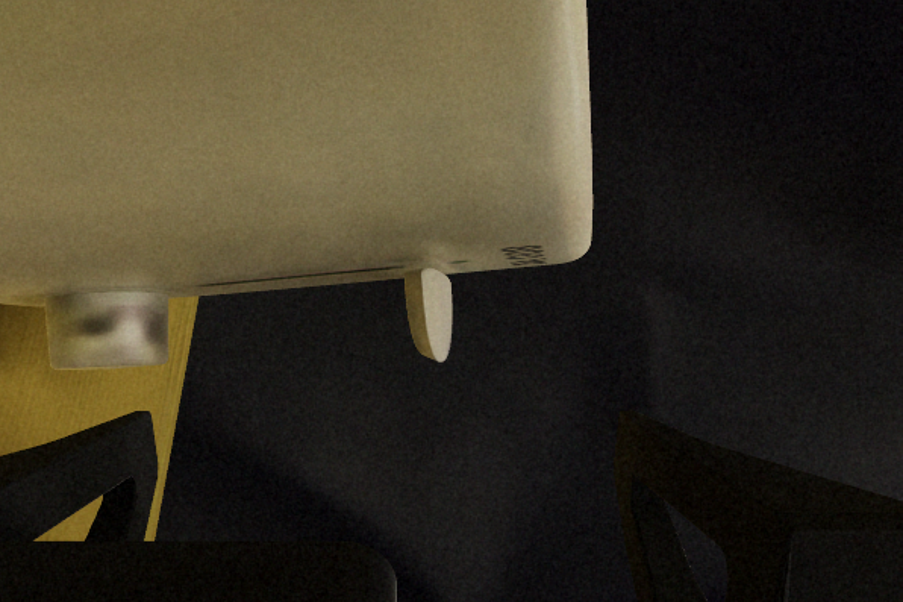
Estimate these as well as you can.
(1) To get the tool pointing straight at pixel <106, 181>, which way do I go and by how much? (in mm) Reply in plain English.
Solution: Slide 52 millimeters to the left and 48 millimeters up.
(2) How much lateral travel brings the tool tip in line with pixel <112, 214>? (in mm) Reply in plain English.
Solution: 52 millimeters to the left, more or less.
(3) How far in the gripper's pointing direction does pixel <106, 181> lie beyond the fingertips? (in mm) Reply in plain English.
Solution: Looks like 14 millimeters.
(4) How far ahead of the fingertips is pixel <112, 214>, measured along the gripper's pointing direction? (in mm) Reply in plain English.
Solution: Roughly 15 millimeters.
